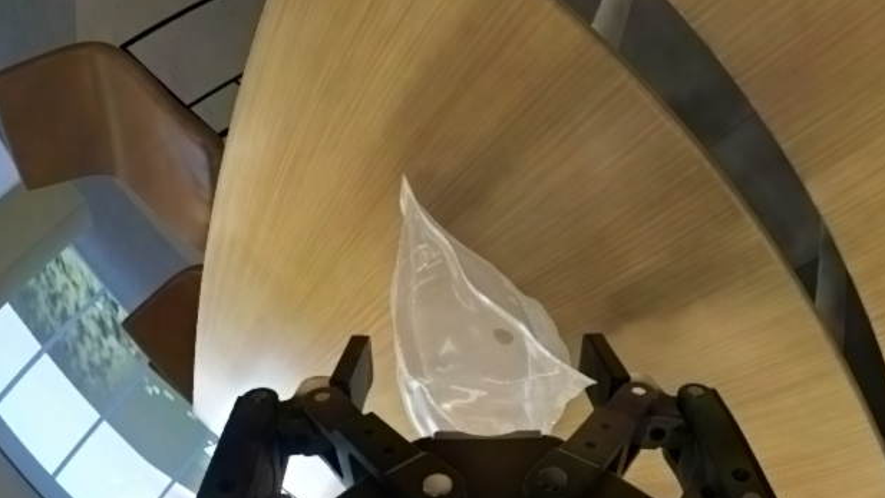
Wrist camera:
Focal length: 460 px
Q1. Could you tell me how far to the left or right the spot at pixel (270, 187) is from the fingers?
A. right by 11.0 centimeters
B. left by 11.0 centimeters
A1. B. left by 11.0 centimeters

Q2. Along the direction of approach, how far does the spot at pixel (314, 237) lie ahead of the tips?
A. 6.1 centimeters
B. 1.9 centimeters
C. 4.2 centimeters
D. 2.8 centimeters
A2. A. 6.1 centimeters

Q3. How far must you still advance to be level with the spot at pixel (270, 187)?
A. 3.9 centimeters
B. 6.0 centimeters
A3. B. 6.0 centimeters

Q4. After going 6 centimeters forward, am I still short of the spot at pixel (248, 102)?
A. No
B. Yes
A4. A. No

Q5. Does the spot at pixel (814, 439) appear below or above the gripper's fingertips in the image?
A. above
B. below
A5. B. below

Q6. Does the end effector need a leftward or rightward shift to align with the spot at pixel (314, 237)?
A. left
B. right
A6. A. left

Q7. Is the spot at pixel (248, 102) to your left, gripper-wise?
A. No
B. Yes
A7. B. Yes

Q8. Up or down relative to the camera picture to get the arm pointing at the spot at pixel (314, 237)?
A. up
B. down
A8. A. up

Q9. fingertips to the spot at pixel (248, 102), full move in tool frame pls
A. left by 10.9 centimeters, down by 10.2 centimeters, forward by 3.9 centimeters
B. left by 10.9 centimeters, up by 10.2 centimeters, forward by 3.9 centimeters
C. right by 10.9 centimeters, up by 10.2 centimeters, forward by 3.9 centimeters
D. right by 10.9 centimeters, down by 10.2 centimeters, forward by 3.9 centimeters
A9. B. left by 10.9 centimeters, up by 10.2 centimeters, forward by 3.9 centimeters

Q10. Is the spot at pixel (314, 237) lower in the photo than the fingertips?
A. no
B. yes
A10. A. no

